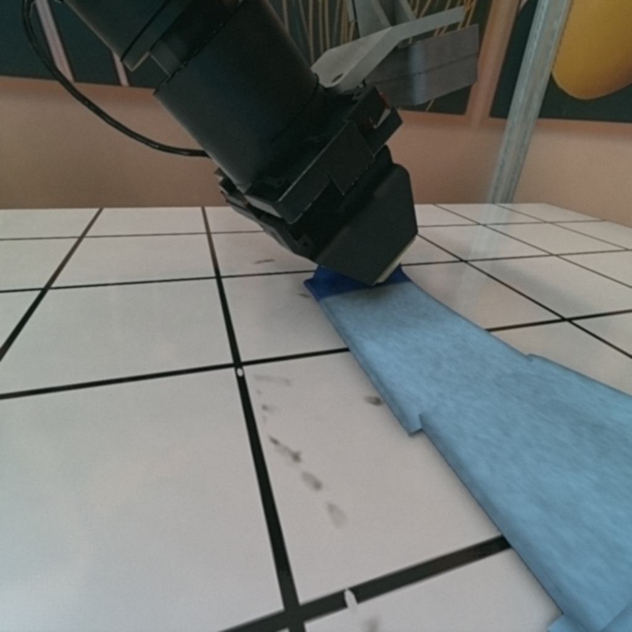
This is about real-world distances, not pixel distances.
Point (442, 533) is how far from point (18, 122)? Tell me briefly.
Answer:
It's about 53.1 cm.
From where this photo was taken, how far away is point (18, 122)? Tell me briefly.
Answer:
That's 39.5 cm.
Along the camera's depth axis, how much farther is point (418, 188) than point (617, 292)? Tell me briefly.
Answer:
31.7 cm, approximately.
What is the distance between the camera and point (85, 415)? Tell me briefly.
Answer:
It's 13.6 cm away.
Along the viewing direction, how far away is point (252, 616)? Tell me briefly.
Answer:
Looks like 8.6 cm.
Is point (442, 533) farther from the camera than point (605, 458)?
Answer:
no
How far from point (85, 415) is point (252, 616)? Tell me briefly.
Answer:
The distance is about 9.3 cm.
